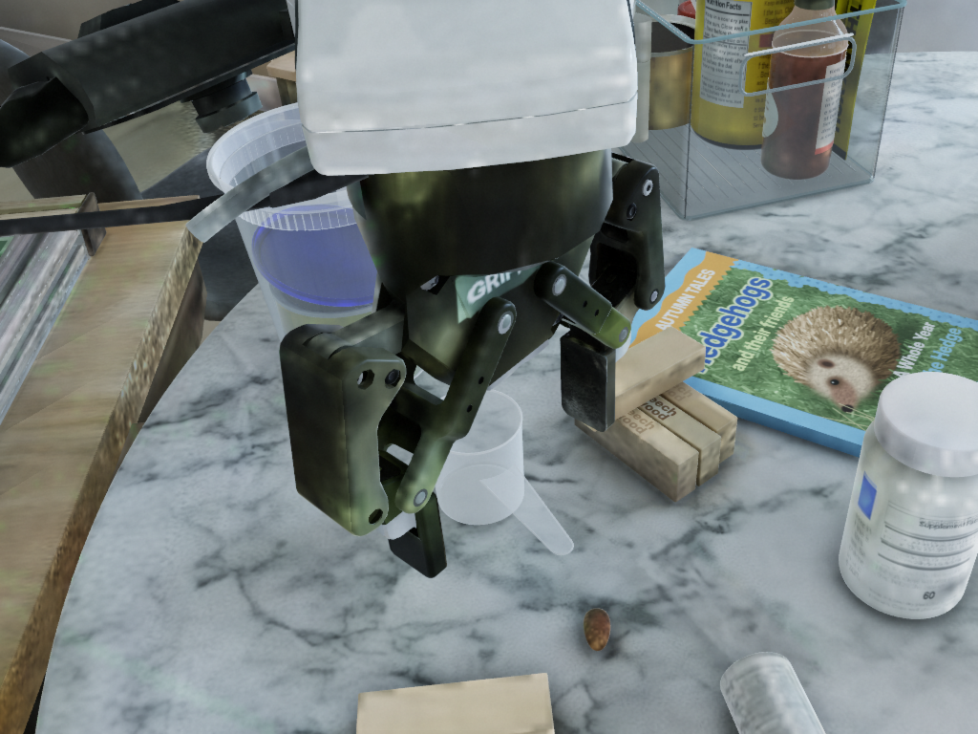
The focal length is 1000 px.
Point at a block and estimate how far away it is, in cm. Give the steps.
Location: (714, 416)
Edge pixels: (678, 384), (734, 447)
Size in the image = sqrt((734 - 678)**2 + (447 - 384)**2) = 84 px
True size ~ 4.2 cm
Depth = focal length * true size / size in the image = 1000 * 4.2 / 84 = 50.0 cm
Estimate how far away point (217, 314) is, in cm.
111.8
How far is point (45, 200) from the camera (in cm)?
76.1
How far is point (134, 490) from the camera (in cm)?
51.7
